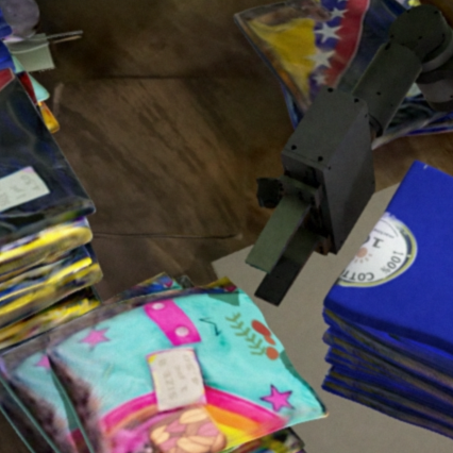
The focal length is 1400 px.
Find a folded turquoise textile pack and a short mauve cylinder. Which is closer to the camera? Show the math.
Folded turquoise textile pack: pixel (166, 369), depth ≈ 115.0 cm
Short mauve cylinder: pixel (28, 24), depth ≈ 158.4 cm
Comparison: 115.0 < 158.4
Closer: folded turquoise textile pack
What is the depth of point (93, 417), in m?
1.12
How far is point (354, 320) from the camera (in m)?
1.15
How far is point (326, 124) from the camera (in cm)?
124.4
